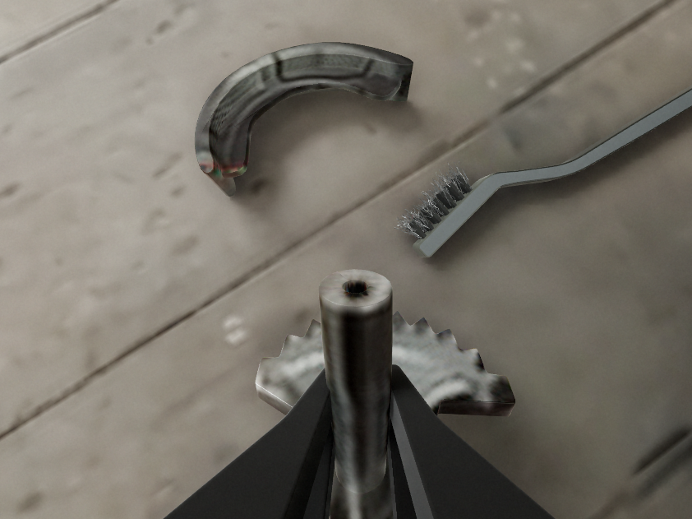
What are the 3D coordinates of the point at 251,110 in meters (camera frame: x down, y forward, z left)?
(-0.072, 0.189, 0.045)

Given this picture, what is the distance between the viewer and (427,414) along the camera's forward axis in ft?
0.254

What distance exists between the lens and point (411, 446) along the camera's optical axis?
0.066 m

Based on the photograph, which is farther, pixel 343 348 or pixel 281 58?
pixel 281 58

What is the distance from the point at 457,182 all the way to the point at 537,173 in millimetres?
40

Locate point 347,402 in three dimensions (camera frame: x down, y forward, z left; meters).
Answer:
(0.033, 0.088, 0.000)

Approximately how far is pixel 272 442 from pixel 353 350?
0.076 ft

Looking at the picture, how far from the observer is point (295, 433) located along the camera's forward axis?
0.233 ft

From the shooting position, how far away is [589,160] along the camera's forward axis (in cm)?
18.5

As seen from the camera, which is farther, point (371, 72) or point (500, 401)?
point (371, 72)

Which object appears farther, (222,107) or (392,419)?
(222,107)

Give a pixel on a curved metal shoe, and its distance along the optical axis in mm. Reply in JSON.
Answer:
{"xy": [288, 69], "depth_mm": 190}

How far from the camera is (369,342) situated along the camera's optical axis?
8.0 cm

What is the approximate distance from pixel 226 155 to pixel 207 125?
0.015m

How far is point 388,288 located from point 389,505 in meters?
0.064

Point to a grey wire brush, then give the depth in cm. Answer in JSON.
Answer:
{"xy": [464, 210], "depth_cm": 18.1}

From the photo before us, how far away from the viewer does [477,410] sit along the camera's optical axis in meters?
0.131

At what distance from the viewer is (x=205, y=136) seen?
17.8 cm

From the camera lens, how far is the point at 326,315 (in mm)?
80
